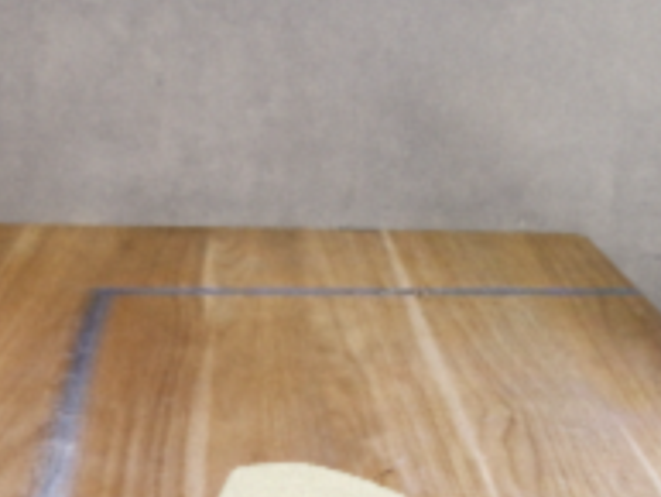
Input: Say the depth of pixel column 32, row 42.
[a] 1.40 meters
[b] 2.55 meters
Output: [a]
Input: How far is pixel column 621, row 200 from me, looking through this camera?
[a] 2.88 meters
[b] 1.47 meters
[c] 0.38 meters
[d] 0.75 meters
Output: [b]
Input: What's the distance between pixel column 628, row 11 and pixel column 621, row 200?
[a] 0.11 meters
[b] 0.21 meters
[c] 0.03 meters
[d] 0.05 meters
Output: [b]
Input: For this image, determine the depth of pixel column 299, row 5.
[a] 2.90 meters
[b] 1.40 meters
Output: [b]
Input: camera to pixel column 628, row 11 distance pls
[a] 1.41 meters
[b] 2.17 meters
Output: [a]
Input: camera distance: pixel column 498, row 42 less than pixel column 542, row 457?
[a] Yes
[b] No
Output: [b]
